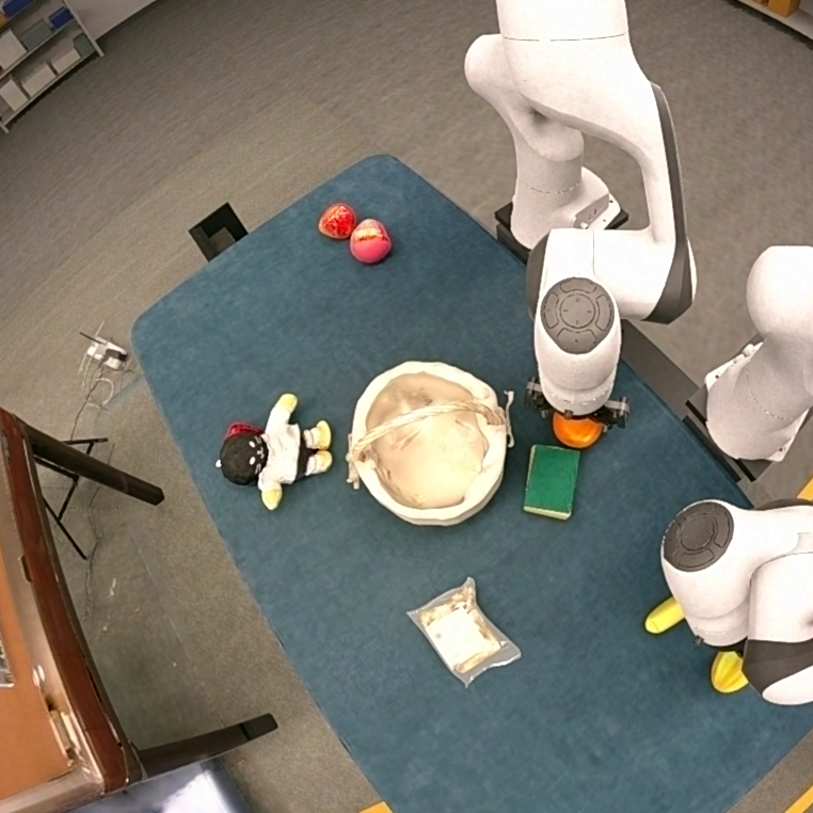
Q: Estimate the white lined basket at x=448, y=474's real width, not how big it looks in the image.
A: 0.215 m.
Q: please estimate depth for the pink peach
A: 0.932 m.
